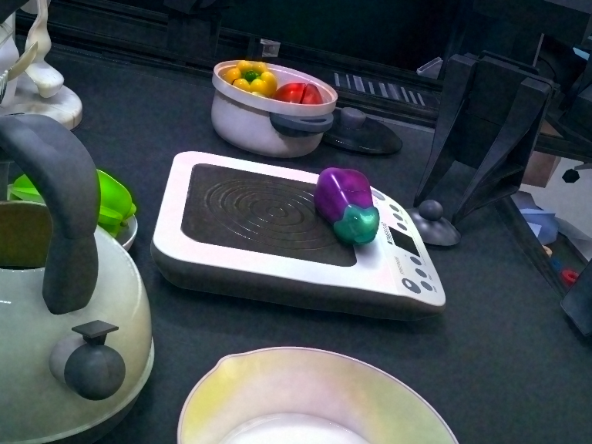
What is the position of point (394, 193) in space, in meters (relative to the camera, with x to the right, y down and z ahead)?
(0.088, -0.025, 0.614)

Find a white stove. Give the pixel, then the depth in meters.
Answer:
(225, 249), 0.396 meters

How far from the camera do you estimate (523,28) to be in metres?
0.552

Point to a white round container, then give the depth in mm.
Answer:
[249,132], 601 mm

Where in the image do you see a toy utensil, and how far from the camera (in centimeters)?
[15,68], 44.1 centimeters

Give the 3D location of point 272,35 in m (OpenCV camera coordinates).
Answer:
(-0.036, -0.283, 1.038)

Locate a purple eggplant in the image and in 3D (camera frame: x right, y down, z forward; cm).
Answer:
[341, 209], at (2.8, -0.8, 43.1)

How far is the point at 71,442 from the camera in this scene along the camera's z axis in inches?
10.91

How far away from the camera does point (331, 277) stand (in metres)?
0.395

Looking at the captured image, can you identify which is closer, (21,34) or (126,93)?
(126,93)

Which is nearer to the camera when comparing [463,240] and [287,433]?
[287,433]

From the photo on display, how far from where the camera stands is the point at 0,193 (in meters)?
0.313

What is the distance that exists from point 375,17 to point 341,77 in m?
0.120

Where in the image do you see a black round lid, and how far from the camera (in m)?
(385, 142), 0.698 m

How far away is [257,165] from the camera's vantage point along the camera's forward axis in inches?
20.29

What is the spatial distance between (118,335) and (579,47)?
478mm

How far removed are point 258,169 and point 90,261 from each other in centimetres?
26.5

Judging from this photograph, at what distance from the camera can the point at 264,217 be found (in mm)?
442

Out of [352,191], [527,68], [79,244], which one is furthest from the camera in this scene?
[527,68]

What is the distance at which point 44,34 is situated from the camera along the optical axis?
559 mm

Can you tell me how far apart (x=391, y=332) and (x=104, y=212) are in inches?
7.38

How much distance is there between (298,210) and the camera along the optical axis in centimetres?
46.2
